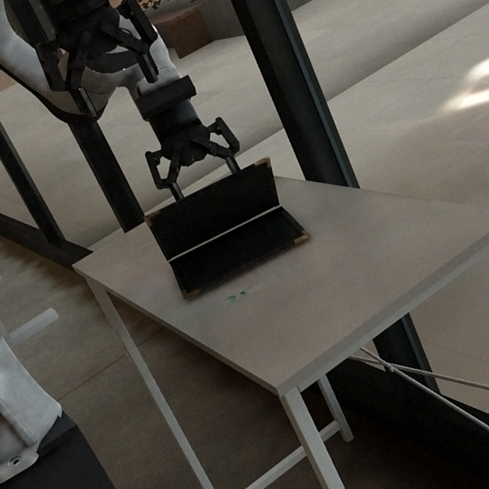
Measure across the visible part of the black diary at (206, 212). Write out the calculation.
True size ~ 21.3 cm
Endpoints: (155, 239), (274, 179)
Size in pixels = sqrt((274 - 155)**2 + (239 - 179)**2) = 133 px
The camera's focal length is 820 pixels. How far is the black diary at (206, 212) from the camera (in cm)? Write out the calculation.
Distance = focal length * true size / size in pixels = 820 * 21.3 / 133 = 131.3 cm
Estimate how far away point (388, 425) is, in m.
1.964
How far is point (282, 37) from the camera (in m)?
1.518
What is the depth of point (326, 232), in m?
1.263
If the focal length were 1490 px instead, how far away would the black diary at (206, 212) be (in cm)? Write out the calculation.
Distance = focal length * true size / size in pixels = 1490 * 21.3 / 133 = 238.6 cm
